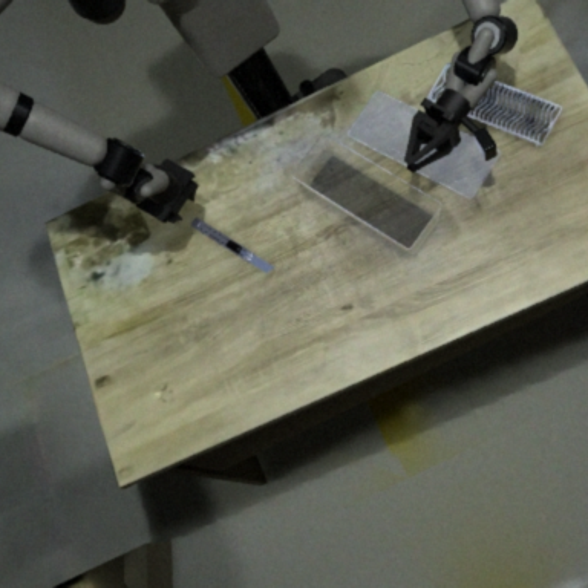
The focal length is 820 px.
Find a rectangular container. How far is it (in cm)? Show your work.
Location: (417, 218)
Opposite edges: (352, 217), (383, 168)
Apparent size = sqrt((383 - 352)^2 + (217 - 168)^2) = 58 px
Physical size ≈ 11.1 cm
Distance from the camera = focal length * physical size / apparent size = 820 * 11.1 / 58 = 156.9 cm
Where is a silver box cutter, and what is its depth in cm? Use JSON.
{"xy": [196, 225], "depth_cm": 161.8}
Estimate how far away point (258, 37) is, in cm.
157.3
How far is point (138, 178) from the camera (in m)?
1.320
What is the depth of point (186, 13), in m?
1.414
